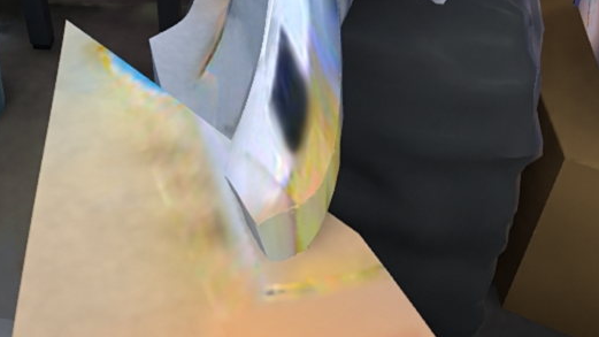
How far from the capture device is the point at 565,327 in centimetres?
136.9

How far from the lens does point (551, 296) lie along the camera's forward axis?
133.5cm

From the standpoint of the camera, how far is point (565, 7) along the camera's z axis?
1.372 meters

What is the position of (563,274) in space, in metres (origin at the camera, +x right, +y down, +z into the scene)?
(0.390, 0.157, 1.292)

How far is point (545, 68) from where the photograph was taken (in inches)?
49.89

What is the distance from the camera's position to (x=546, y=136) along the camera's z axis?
1207mm

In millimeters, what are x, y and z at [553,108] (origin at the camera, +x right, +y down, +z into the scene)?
(351, -83, 1208)

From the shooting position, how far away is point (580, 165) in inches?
45.04

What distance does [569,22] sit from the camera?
1346 mm

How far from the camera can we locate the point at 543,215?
1231 millimetres

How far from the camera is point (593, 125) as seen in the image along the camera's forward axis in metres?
1.189
